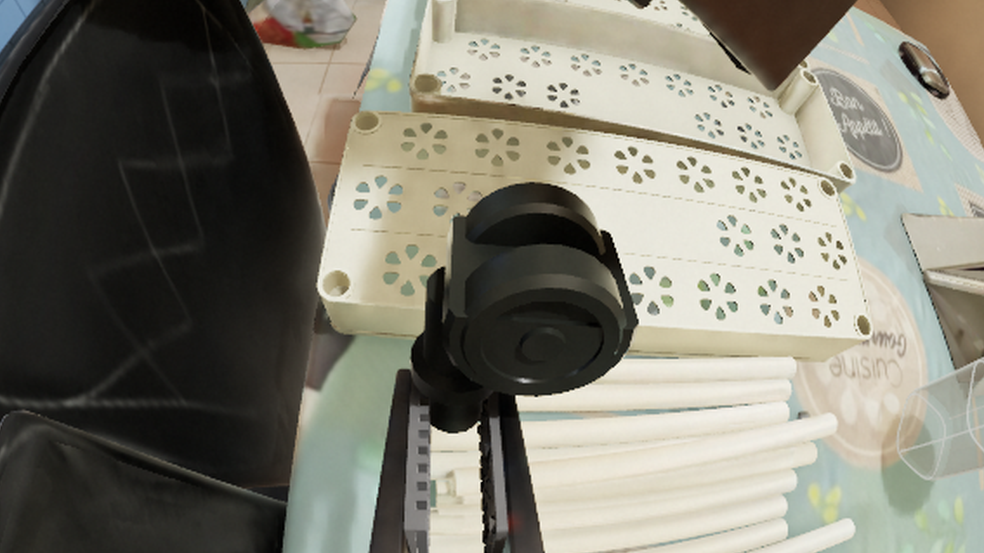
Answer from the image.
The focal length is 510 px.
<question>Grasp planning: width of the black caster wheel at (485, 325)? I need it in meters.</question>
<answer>0.038 m, roughly.</answer>
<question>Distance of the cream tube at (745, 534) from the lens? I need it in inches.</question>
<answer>It's roughly 9.5 in from the lens.</answer>
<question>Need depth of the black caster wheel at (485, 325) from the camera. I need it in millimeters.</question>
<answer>About 77 mm from the camera.</answer>
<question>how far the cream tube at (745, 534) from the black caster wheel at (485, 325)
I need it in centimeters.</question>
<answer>About 27.7 cm.</answer>
